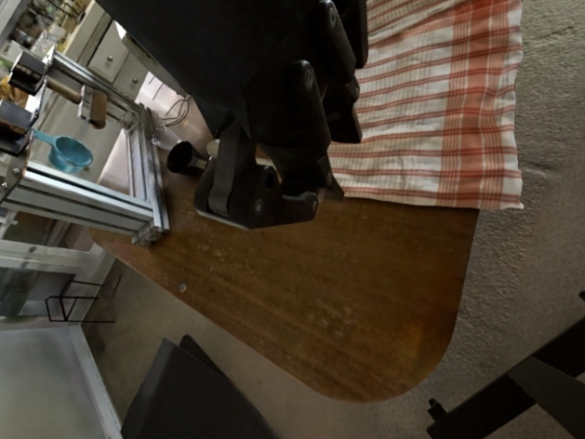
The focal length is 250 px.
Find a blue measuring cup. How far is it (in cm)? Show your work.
Pixel: (68, 156)
Edges: (59, 169), (66, 135)
Span in the image = √((66 − 59)² + (169 − 135)²) = 35 px
Physical span ≈ 7.1 cm
Depth = focal length × physical span ÷ span in the image = 250 × 7.1 ÷ 35 = 50.7 cm
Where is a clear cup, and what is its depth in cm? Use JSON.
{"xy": [167, 135], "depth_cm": 60.0}
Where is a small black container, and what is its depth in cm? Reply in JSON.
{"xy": [177, 162], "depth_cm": 61.6}
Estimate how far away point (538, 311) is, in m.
0.774
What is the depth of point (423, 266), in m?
0.300
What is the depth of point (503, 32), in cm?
32.7
